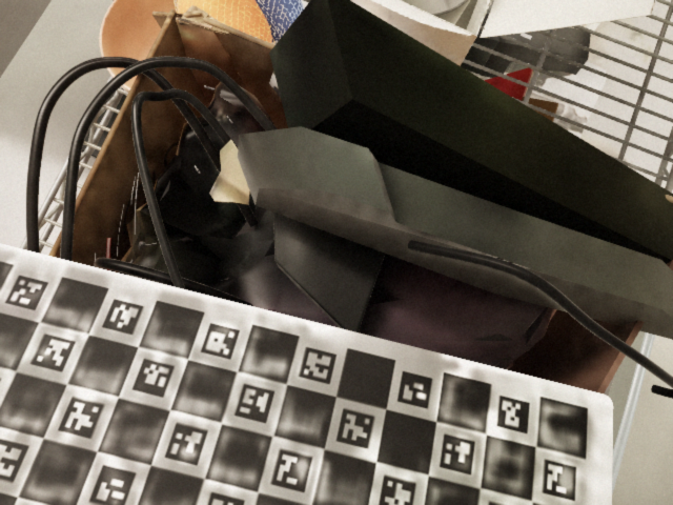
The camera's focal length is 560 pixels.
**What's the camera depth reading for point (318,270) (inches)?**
12.2 in

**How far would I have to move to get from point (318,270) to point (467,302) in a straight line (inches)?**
3.5 in

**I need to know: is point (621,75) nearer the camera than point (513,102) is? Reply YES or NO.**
NO

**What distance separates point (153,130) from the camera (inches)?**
14.4 in

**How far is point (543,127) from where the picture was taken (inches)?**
11.2 in

